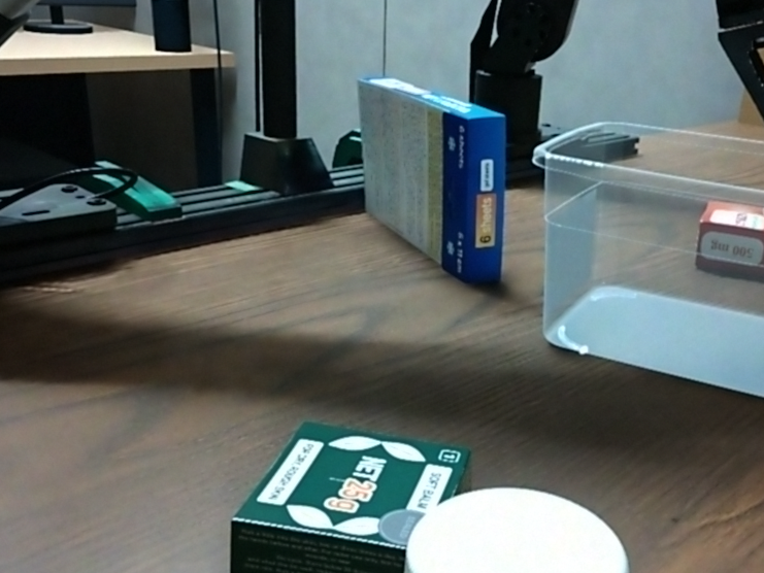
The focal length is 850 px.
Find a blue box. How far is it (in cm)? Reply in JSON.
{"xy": [437, 211], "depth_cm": 54.7}
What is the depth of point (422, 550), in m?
0.110
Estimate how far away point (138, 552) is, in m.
0.277
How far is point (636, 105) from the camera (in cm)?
136.6
